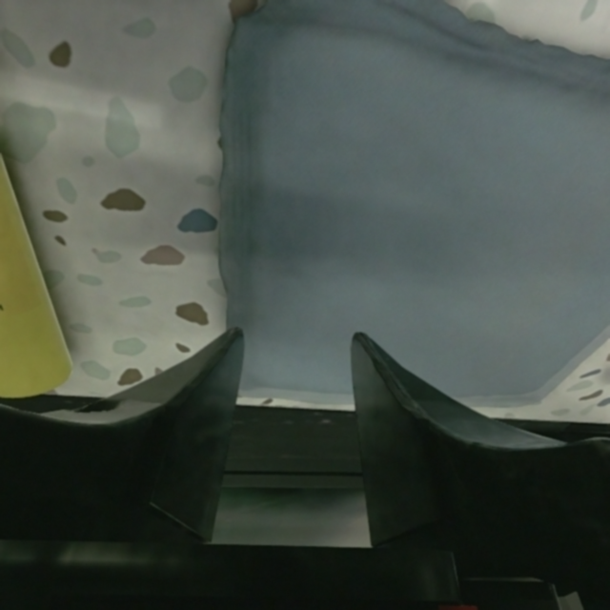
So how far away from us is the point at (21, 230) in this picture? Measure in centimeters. Estimated at 15.0 centimeters.
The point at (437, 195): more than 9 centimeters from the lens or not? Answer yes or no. yes
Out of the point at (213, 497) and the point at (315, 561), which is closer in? The point at (315, 561), I think.
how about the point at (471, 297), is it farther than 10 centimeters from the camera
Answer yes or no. yes
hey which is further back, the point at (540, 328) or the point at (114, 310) The more distant is the point at (540, 328).
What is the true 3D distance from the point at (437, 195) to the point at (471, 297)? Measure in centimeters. My estimate is 7.1 centimeters.
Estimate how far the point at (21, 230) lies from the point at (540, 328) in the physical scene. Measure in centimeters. Around 27.9 centimeters.
